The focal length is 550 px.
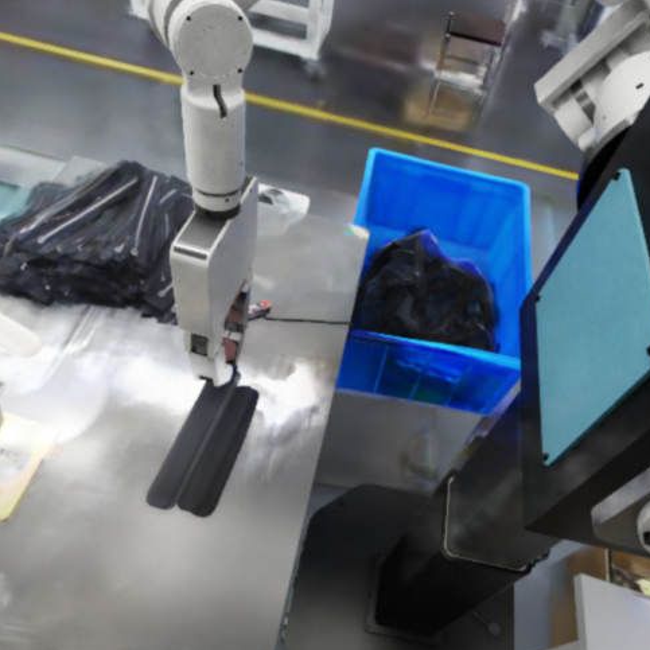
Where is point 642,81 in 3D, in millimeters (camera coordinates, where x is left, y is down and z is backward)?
(-336, -256, -573)

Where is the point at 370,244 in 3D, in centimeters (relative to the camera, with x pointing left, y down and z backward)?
(-11.8, -20.1, -139.2)

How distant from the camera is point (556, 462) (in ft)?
1.46

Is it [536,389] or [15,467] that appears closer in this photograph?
[536,389]

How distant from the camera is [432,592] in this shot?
0.90 metres

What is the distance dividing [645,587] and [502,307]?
845 millimetres

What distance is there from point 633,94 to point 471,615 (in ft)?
3.64

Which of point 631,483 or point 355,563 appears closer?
point 631,483

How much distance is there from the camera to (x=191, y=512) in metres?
0.66

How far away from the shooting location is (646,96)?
0.55 meters

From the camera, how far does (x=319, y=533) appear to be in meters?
1.28

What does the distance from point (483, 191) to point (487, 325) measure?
1.184 ft

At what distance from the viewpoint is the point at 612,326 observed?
0.40m

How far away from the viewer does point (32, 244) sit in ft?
2.65

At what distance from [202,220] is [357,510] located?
971 millimetres

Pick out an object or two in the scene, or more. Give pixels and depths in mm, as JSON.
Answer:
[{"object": "dark fabric strip", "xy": [203, 474], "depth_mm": 693}]

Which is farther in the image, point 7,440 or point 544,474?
point 7,440

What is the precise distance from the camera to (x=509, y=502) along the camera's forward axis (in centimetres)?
61.1
